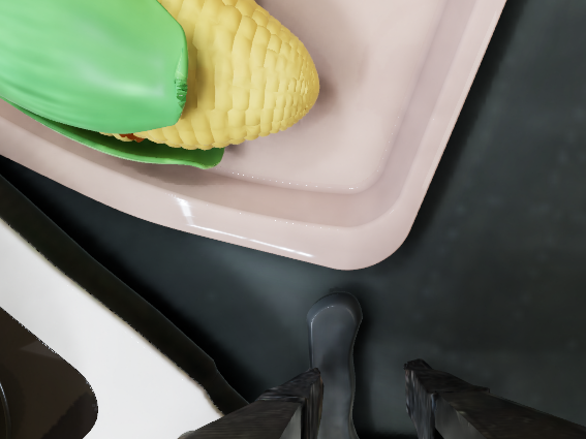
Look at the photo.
Input: Pick whichever of the spot at pixel (360, 431) and the spot at pixel (203, 164) is closer to the fingertips.
Output: spot at pixel (360, 431)
Input: Tell me which way, left or right, the TCP should go for the spot at pixel (431, 117).
Output: right
Input: How far from the camera would you say the spot at pixel (431, 117) is (millimeters)? Leave out the unit.
Output: 120
